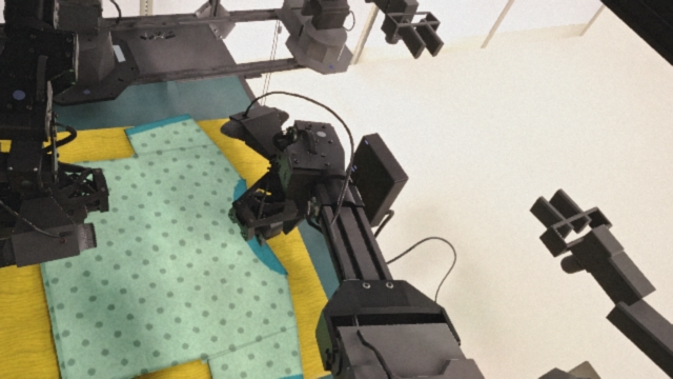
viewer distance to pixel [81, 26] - 91 cm
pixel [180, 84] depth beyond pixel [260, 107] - 36 cm
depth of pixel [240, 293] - 74 cm
